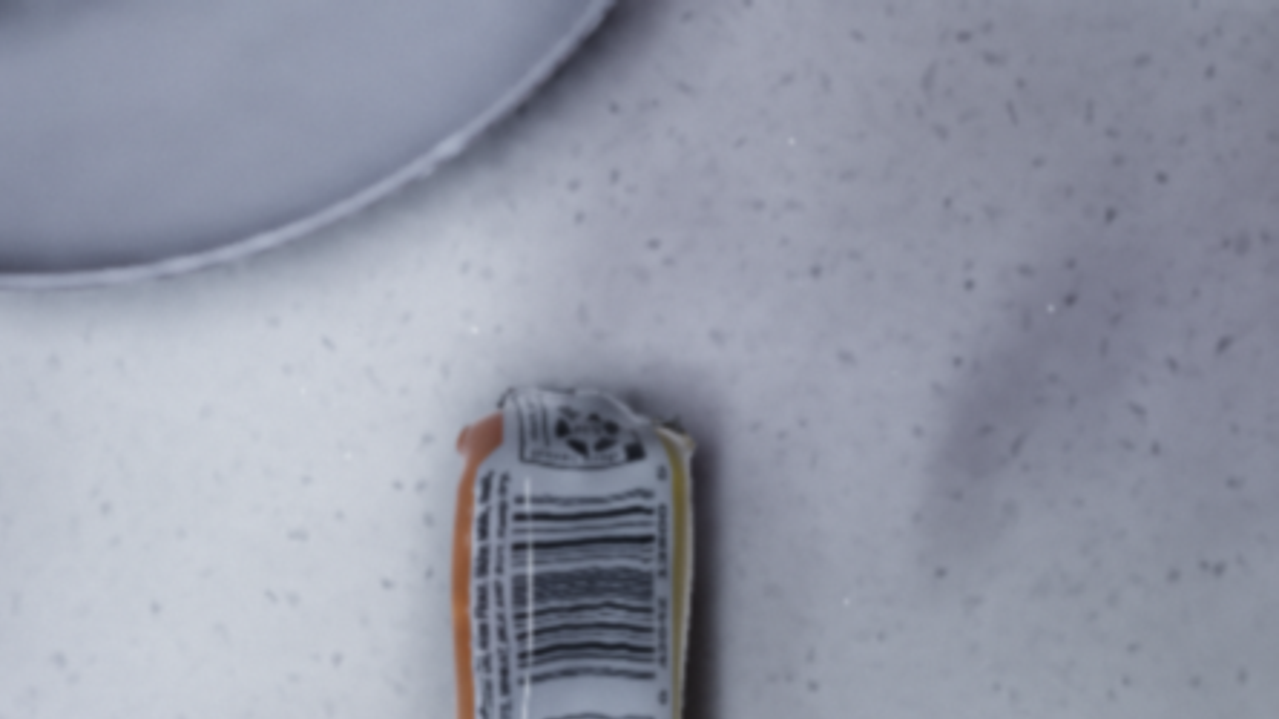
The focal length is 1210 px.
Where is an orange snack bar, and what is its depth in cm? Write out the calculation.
Location: (538, 591)
Edge pixels: (454, 651), (683, 657)
Size in pixels = √((683 - 454)² + (657 - 651)²) = 229 px
Actual size ≈ 4.0 cm
Depth = focal length · actual size / size in pixels = 1210 · 4.0 / 229 = 21.1 cm
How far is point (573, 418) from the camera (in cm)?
21.8
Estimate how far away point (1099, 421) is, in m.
0.232
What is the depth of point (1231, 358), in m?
0.231
